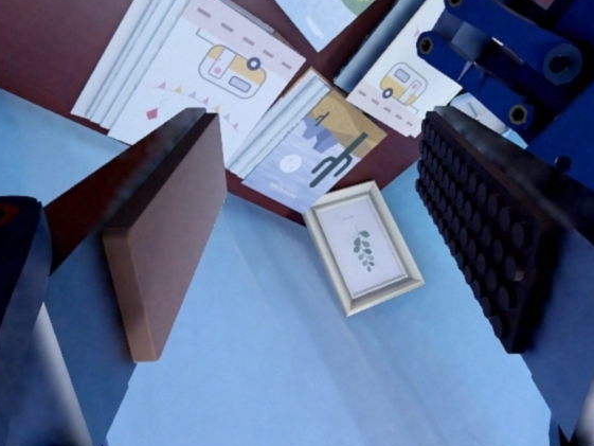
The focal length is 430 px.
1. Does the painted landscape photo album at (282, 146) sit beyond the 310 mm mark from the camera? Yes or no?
yes
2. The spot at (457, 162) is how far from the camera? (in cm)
I'd say 7.1 cm.
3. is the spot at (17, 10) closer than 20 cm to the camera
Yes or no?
no
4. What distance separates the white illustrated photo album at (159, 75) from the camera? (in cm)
I'd say 41.1 cm.
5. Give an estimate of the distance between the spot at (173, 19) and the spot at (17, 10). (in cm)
I'd say 11.7 cm.
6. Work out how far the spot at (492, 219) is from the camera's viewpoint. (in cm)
Roughly 6.0 cm from the viewpoint.
